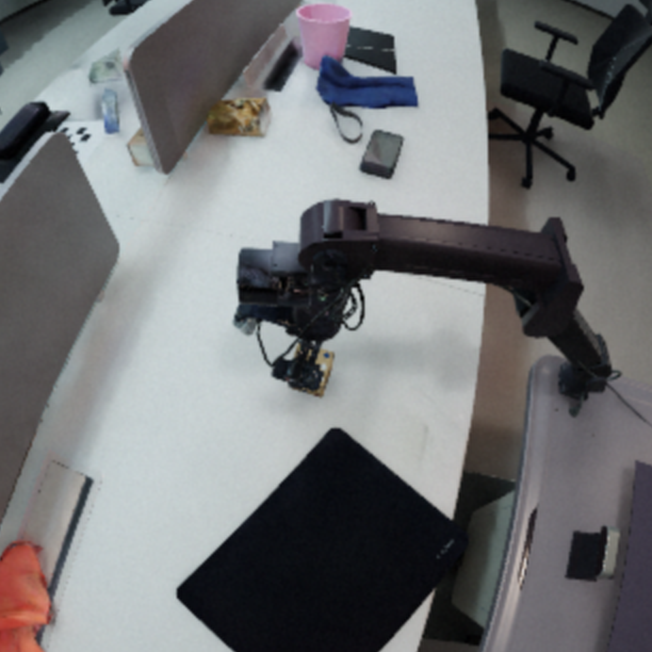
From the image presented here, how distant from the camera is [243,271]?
0.43 meters

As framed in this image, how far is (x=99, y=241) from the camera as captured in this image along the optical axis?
0.70m

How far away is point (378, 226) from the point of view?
0.38 metres

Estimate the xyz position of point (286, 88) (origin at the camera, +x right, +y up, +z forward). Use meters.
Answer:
(-0.095, 0.657, 1.094)

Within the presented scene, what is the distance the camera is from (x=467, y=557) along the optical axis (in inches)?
42.13

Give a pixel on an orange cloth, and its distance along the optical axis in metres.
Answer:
[13, 606], 0.464 metres

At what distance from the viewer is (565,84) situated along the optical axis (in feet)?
4.86

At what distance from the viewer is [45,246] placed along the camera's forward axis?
55.4 centimetres

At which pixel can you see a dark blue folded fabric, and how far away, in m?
[380,88], 1.082 m

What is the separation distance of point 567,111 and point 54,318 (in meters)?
2.07

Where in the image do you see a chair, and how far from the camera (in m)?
(533, 82), 1.701 m

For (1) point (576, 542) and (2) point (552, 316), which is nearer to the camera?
(2) point (552, 316)

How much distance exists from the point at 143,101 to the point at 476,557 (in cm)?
130.5

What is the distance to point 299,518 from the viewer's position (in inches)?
23.52

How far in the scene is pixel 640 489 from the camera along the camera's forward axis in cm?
58.8

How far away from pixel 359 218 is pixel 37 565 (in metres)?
0.68

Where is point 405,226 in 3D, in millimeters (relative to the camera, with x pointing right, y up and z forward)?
(72, 89, 385)

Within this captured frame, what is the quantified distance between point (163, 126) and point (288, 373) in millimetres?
615

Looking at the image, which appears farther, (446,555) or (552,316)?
(446,555)

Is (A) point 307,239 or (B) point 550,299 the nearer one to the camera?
(A) point 307,239
